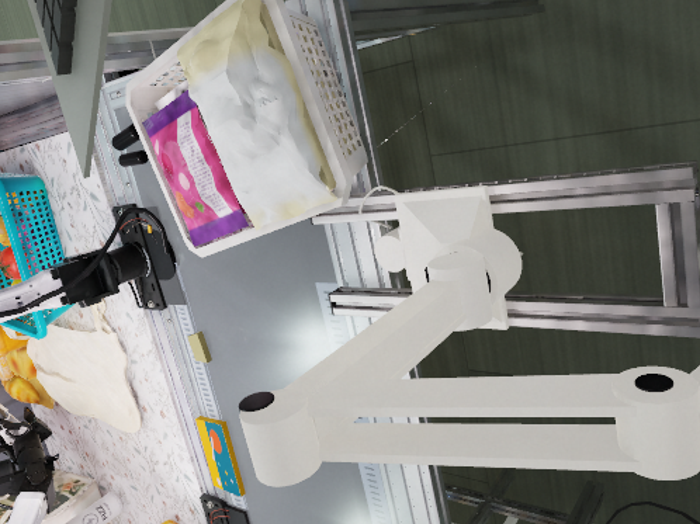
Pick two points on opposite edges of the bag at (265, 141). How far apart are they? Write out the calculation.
Physical span: about 22.6 cm
Endpoints: (214, 18), (297, 216)
Span in pixels = sqrt((297 - 214)^2 + (216 - 18)^2) = 215 px
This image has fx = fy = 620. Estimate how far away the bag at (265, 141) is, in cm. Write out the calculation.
Distance from the camera = focal length * physical span / span in pixels = 620 * 22.6 / 215 = 65.2 cm
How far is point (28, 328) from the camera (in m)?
1.29
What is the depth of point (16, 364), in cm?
153.7
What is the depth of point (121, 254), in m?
1.06
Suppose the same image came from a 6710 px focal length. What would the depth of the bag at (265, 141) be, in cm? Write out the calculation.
Distance from the camera = focal length * physical span / span in pixels = 6710 * 22.6 / 215 = 705.3 cm
